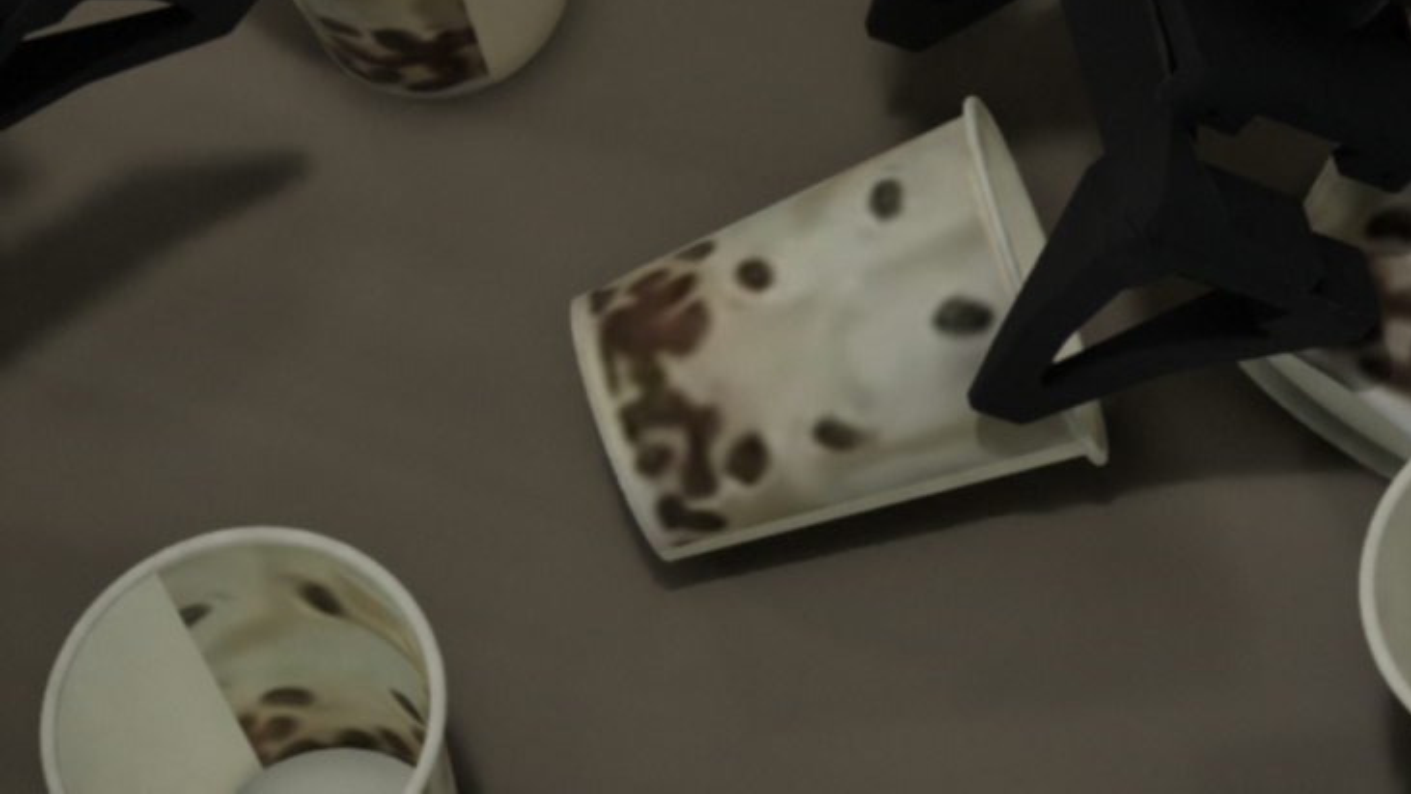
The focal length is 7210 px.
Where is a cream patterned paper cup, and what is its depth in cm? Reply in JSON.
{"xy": [800, 321], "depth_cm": 142.0}
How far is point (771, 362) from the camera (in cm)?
142.1
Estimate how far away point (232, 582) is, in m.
1.397
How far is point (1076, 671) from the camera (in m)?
1.450
